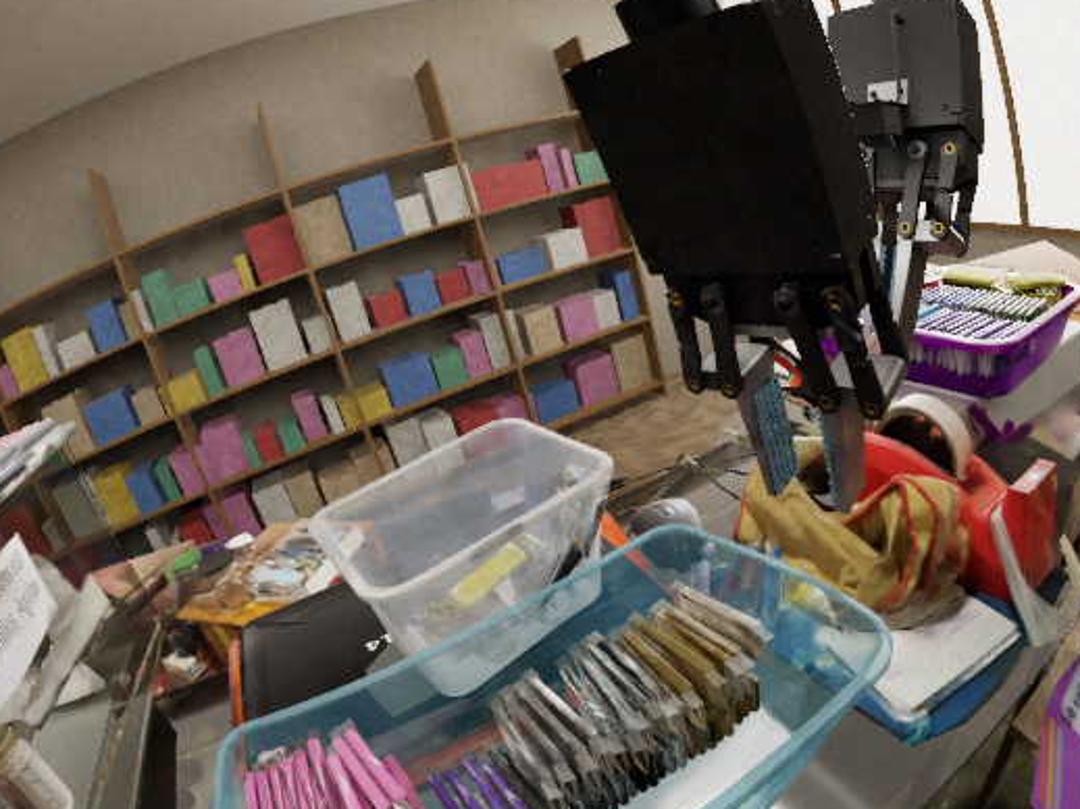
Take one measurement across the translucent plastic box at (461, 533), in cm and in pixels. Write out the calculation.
Physical size ≈ 19.2 cm
Endpoints: (353, 589), (609, 457)
Apparent size = √((609 - 353)² + (589 - 457)²) = 288 px
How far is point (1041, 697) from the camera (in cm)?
54.9
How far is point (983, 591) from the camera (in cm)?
36.9
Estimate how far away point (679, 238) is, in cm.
22.7
